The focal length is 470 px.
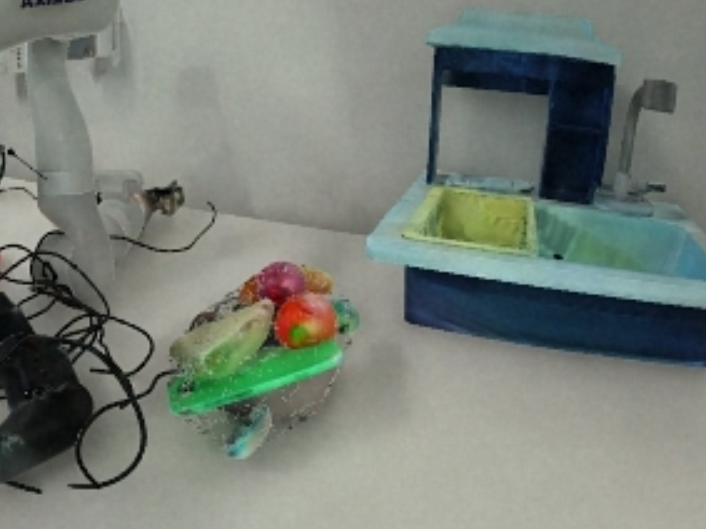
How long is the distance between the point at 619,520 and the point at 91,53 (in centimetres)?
94.7

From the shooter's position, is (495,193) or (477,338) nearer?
(477,338)

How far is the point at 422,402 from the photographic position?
391mm

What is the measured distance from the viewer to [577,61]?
0.48 metres

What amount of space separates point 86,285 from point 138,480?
0.27 m

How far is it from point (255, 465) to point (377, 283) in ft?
1.01

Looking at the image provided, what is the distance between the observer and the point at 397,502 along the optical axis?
29.7 cm

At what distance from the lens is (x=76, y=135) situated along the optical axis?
1.433 ft

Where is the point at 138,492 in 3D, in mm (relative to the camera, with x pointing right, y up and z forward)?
(-147, -166, 282)

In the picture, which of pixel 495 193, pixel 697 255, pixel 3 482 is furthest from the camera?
pixel 495 193

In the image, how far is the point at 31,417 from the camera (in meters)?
0.27

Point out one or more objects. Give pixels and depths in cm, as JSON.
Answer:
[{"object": "toy dish rack", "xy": [460, 218], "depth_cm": 58.7}, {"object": "blue toy sink", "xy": [664, 288], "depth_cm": 36.0}]

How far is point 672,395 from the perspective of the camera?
37.7cm

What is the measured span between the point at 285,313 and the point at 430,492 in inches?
6.66

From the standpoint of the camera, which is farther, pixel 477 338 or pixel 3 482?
pixel 477 338

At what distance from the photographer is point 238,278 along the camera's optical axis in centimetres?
57.7

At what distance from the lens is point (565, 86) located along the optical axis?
0.54 metres

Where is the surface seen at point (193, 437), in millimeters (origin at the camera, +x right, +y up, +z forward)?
(-123, -139, 338)
